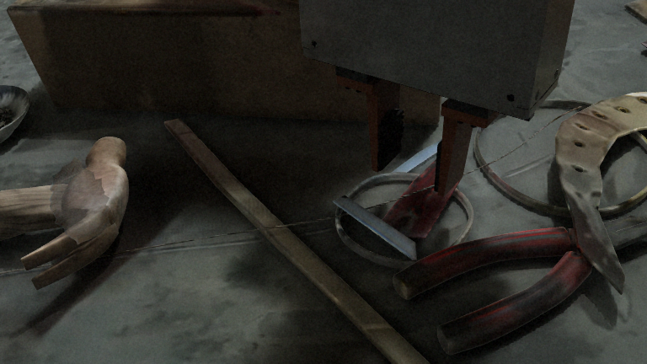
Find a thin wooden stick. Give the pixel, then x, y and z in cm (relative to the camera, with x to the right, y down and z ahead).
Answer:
(391, 336), at (3.7, 8.5, 34.2)

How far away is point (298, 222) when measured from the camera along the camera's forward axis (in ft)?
1.369

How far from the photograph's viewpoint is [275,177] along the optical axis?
473 mm

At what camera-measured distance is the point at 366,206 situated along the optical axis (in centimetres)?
43.9

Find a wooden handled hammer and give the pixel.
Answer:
(88, 209)

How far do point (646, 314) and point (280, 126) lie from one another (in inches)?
12.08

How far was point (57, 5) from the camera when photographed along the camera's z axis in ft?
1.651

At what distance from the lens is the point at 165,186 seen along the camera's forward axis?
47.5cm

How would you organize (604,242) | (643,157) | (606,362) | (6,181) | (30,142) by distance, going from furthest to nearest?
(30,142) > (6,181) > (643,157) > (604,242) > (606,362)

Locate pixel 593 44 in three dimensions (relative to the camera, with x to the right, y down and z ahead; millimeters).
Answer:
(260, -133, 599)

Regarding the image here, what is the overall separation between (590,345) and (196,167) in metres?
0.306

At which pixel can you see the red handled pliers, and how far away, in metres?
(576, 267), 0.359 metres

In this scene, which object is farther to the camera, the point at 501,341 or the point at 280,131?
the point at 280,131

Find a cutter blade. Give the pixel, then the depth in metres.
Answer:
(370, 223), 0.412 metres

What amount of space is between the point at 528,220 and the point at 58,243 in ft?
0.977

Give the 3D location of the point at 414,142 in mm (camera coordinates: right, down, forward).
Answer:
(72, -31, 495)

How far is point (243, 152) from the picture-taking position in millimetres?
503

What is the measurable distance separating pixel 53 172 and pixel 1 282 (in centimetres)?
11.9

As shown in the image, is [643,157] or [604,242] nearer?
[604,242]

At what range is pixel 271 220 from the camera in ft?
1.392

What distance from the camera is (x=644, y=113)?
1.587 feet

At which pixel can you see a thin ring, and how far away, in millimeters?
(545,207), 416 millimeters
